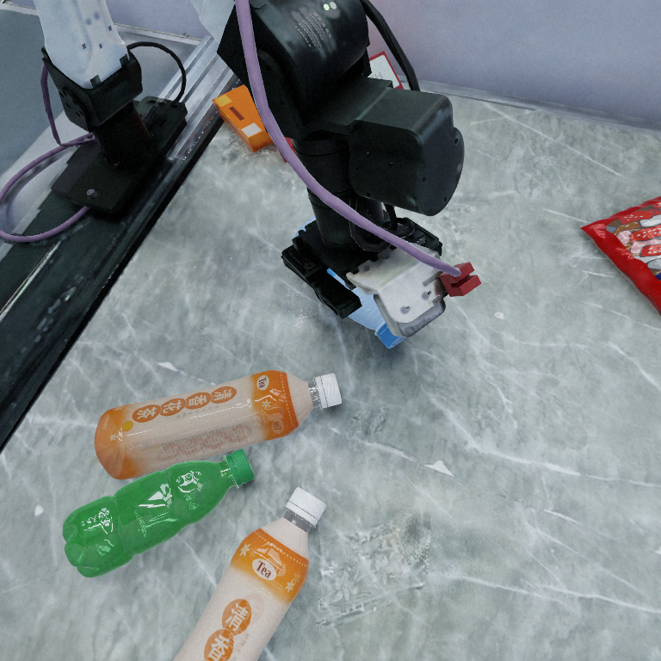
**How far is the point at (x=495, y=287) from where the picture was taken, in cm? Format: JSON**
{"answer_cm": 52.5}

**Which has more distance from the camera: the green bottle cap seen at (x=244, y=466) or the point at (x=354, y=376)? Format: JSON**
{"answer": "point at (x=354, y=376)"}

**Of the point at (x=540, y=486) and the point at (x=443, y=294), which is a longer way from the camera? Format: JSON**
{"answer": "point at (x=540, y=486)"}

